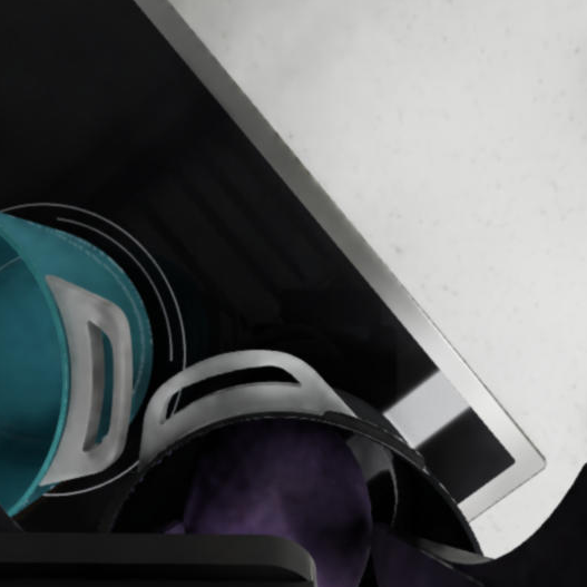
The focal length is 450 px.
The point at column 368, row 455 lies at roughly eight inches from the camera.
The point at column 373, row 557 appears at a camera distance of six inches.
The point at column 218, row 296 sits eight inches from the camera.
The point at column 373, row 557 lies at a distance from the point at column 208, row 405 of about three inches.
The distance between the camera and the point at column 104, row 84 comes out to eight inches.
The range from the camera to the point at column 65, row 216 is eight inches.
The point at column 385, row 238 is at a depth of eight inches.
